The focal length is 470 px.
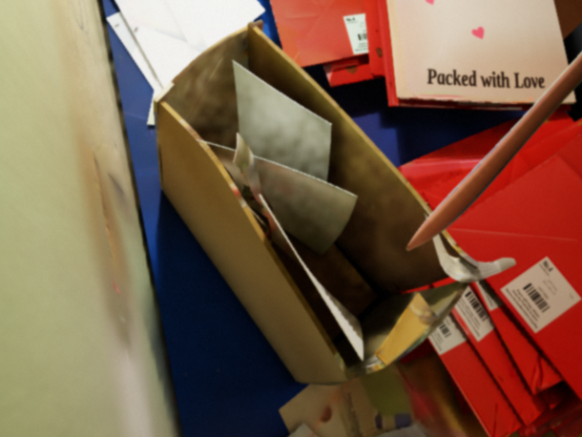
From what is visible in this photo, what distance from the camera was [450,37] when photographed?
19.27 inches

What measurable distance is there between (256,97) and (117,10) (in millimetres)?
302

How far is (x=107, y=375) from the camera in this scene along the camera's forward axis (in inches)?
9.90

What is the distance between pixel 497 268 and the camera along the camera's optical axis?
321mm

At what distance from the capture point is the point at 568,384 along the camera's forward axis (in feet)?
1.327

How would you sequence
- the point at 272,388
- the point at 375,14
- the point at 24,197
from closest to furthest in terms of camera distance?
the point at 24,197
the point at 272,388
the point at 375,14

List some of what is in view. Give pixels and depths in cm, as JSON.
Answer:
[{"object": "red gift bag", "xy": [471, 378], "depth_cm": 42.3}]

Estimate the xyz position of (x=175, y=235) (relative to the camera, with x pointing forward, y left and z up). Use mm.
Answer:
(477, 117, -17)

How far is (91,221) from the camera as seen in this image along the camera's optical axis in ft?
0.962

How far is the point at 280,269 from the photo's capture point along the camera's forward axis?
0.285 meters

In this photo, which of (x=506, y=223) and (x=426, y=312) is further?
(x=506, y=223)

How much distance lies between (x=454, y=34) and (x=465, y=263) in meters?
0.295

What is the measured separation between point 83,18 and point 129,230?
0.672 ft

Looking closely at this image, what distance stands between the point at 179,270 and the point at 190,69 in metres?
0.209

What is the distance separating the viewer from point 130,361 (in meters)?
0.312

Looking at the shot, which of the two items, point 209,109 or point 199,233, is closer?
point 209,109

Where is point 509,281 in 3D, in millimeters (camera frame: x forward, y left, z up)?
(416, -193, -56)

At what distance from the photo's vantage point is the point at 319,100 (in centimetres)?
34.0
